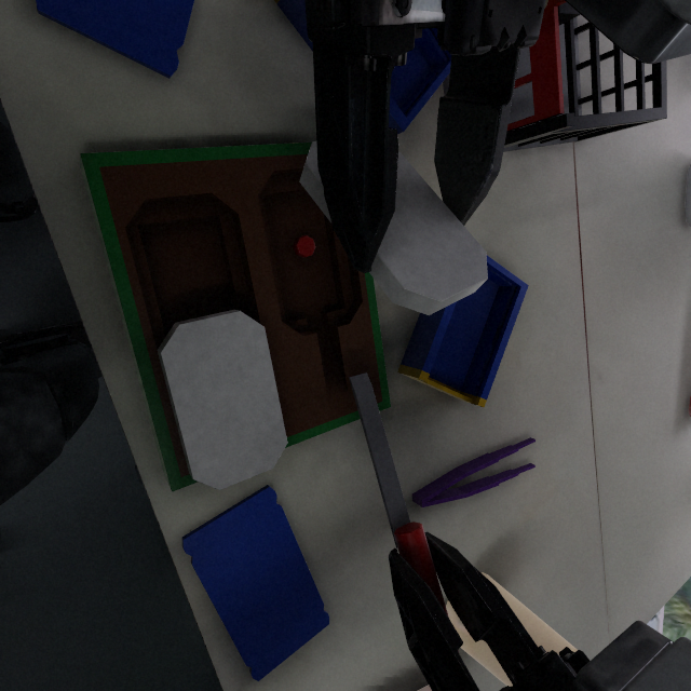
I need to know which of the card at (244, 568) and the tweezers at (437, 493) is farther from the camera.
The tweezers
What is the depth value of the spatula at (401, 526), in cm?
24.9 centimetres
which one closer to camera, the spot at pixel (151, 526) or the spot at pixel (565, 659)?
The spot at pixel (565, 659)
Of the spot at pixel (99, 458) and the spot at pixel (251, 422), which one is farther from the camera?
The spot at pixel (99, 458)
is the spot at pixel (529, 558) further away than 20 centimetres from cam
Yes
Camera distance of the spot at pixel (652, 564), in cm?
57.3 centimetres
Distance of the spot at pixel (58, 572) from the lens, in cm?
96.9 centimetres
